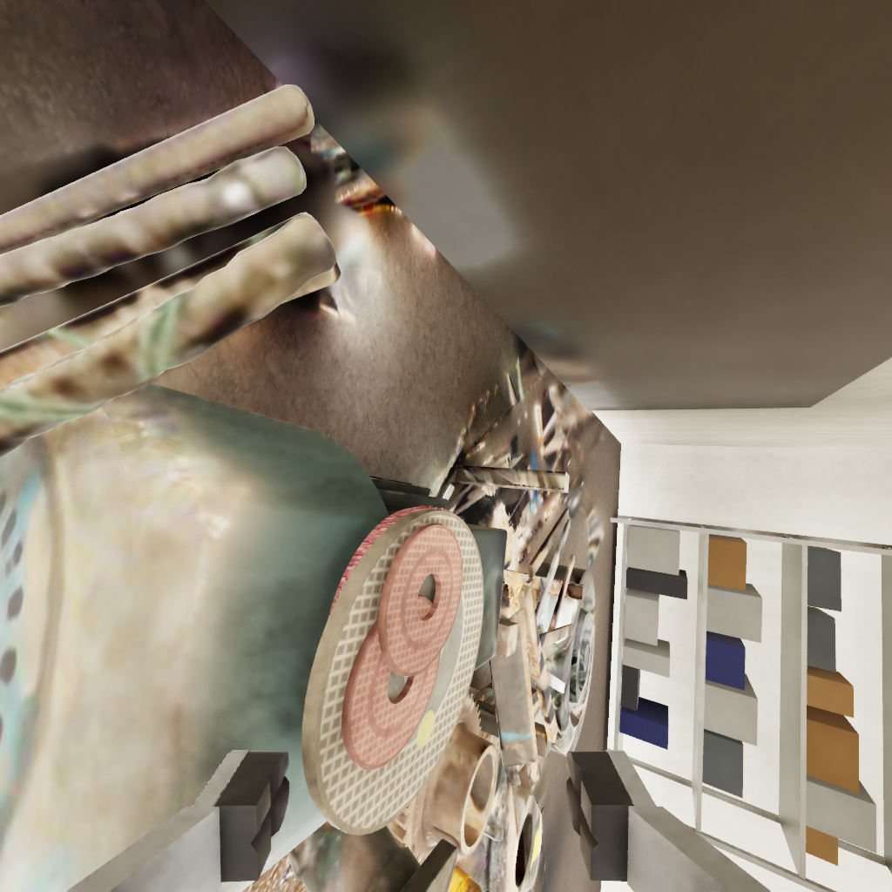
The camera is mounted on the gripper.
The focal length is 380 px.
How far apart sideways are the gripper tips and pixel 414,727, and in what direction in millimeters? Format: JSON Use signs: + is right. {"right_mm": -6}
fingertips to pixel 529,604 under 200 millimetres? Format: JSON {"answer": false}
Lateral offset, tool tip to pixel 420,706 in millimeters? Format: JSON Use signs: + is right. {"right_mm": -4}
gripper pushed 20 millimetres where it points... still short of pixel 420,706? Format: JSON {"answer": true}
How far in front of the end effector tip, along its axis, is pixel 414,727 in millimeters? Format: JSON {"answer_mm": 28}
